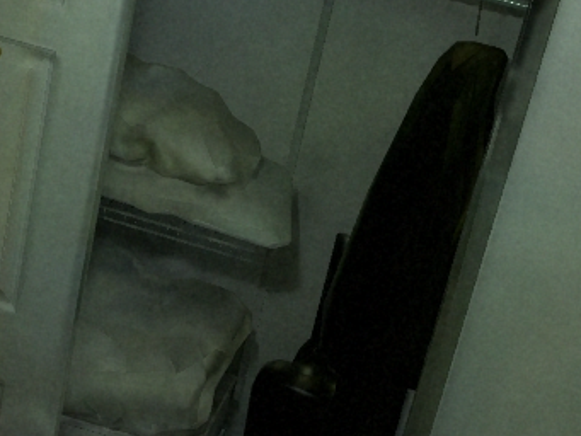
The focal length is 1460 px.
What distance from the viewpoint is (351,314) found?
349.8 centimetres

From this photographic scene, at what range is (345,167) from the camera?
3.84 metres

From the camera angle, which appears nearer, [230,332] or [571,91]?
[571,91]

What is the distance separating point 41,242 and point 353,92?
3.277 ft

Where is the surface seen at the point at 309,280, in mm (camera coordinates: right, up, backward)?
(51, -169, -3966)

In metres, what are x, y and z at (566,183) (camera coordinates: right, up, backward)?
(0.534, 0.067, -2.848)

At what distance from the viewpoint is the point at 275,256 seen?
3964 mm

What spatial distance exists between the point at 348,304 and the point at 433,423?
0.50 metres

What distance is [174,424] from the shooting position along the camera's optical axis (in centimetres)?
348.0

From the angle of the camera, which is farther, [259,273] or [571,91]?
[259,273]

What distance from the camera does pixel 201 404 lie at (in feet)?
11.38

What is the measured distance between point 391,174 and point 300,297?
0.72 meters

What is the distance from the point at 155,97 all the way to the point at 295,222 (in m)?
0.72

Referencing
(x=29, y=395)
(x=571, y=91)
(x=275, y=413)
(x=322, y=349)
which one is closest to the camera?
(x=571, y=91)

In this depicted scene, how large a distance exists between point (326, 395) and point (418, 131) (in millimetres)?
859

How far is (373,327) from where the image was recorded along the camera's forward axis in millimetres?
3477

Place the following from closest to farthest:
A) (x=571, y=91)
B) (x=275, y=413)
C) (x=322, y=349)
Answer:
(x=571, y=91), (x=322, y=349), (x=275, y=413)

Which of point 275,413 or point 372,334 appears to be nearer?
point 372,334

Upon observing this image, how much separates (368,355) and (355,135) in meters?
0.61

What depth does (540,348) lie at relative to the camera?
2.97m

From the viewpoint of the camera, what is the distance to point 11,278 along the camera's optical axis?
321.5 cm

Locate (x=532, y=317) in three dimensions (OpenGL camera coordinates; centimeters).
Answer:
(48.7, -20.1, -295.4)

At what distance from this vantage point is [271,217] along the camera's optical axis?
3.39m
